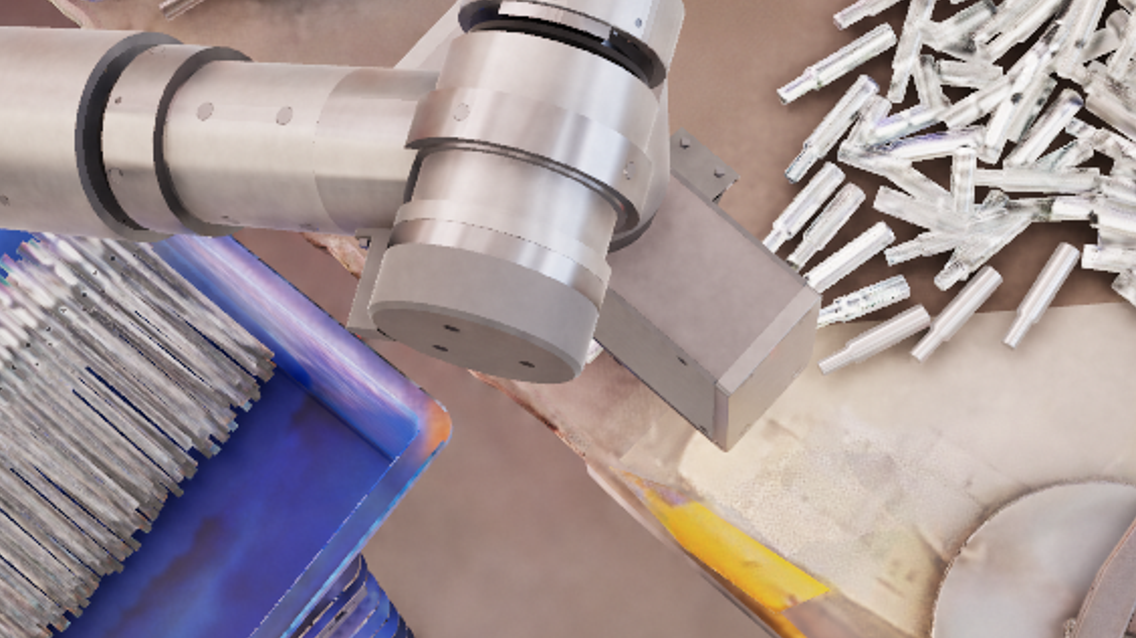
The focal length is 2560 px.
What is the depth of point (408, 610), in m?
1.513
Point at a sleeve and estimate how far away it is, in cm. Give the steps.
Position in the image: (1058, 267)
Edge pixels: (1007, 347), (1072, 246)
Span in the image = √((1072 - 1007)² + (347 - 246)²) = 120 px
True span ≈ 4.6 cm
Distance from the camera = focal length × true span / span in the image = 2560 × 4.6 / 120 = 98.1 cm
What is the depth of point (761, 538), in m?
0.950
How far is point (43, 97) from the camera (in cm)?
71.0
